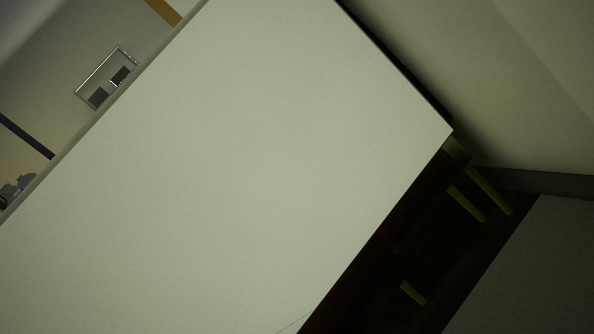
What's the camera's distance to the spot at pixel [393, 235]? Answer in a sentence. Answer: The estimated depth of the spot at pixel [393, 235] from the camera is 5.1ft.
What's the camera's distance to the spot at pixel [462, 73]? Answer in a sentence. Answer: The estimated depth of the spot at pixel [462, 73] from the camera is 4.7ft.
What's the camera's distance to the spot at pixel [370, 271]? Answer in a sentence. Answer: The estimated depth of the spot at pixel [370, 271] from the camera is 5.1ft.
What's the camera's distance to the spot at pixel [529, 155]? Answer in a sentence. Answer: The estimated depth of the spot at pixel [529, 155] from the camera is 5.1ft.
